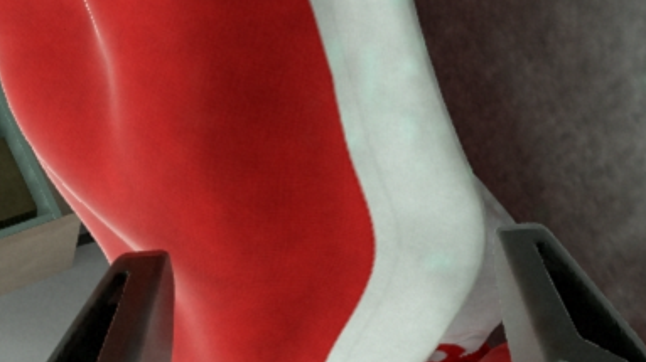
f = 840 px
Q: Next, the distance between the brown box seen at (7, 204) and the spot at (383, 325). Report lengths in inches.
A: 70.6
Q: Give me the depth of the brown box seen at (7, 204). Report lengths in inches.
A: 70.6
Q: The spot at (540, 36) vs the spot at (339, 2): is the first one nearer the camera? Yes or no?
A: No
Q: Is the spot at (454, 293) further away from the camera than the spot at (491, 4)? Yes or no?
A: No
Q: quick q: the spot at (301, 261) under 10 in from the cam? Yes or no?
A: Yes
Q: How distant is the spot at (301, 261) from the spot at (339, 2)? Report lengths in inches.
A: 1.6
Q: Which one is closer up, the spot at (522, 357) or the spot at (383, 325)?
A: spot at (522, 357)
